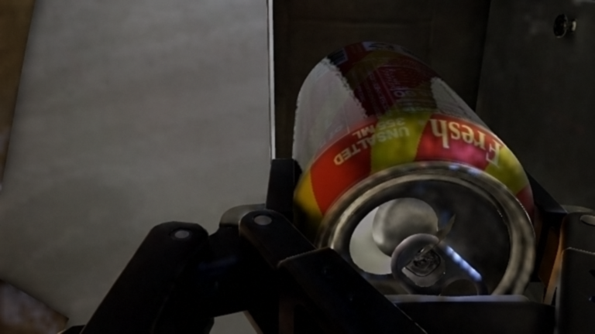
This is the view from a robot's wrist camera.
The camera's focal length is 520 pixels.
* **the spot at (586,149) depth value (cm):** 65.4
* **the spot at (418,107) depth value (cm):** 13.2
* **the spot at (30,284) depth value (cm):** 45.1
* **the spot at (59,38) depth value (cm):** 37.0
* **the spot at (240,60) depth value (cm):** 37.6
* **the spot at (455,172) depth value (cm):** 11.7
